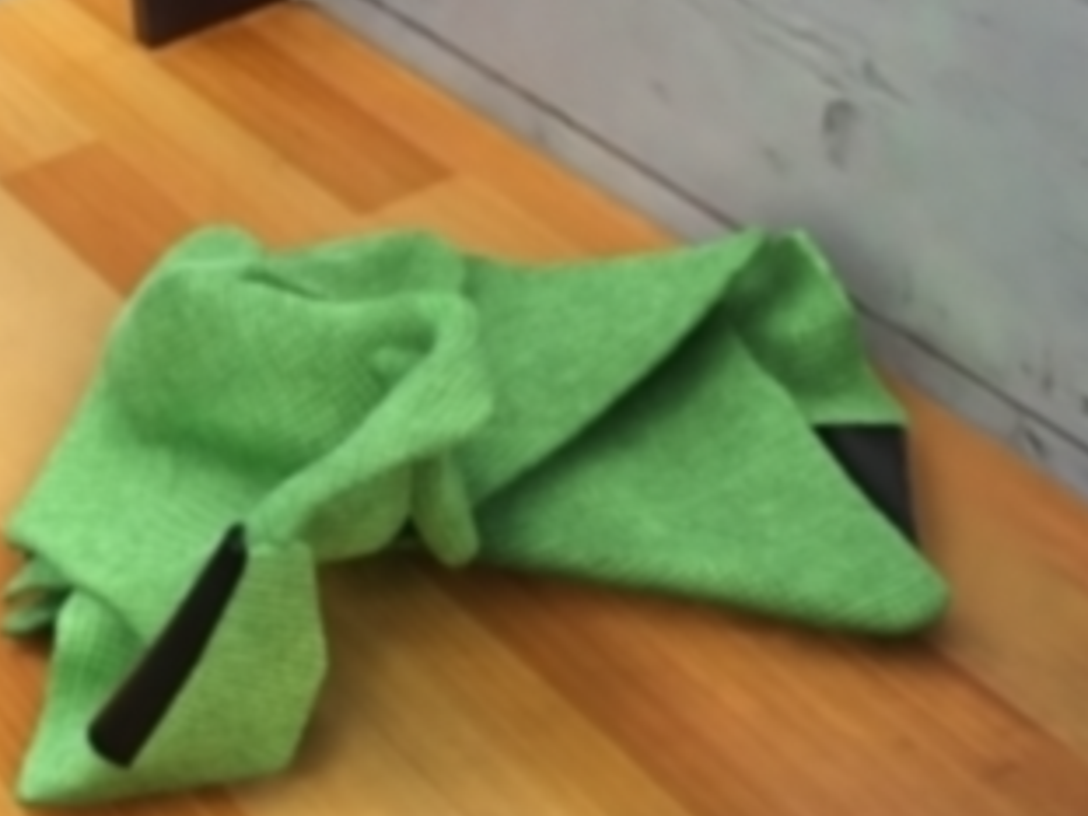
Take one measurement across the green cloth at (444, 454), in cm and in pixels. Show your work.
Actual size ≈ 17.3 cm
Edges: (18, 549), (867, 361)
Size in the image = √((867 - 18)² + (549 - 361)²) = 870 px
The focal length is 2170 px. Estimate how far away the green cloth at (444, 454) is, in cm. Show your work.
Depth = focal length × actual size / size in the image = 2170 × 17.3 / 870 = 43.2 cm
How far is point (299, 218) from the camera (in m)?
0.519
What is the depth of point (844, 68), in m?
0.428
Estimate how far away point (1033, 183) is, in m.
0.396
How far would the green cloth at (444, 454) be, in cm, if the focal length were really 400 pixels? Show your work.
Depth = focal length × actual size / size in the image = 400 × 17.3 / 870 = 8.0 cm
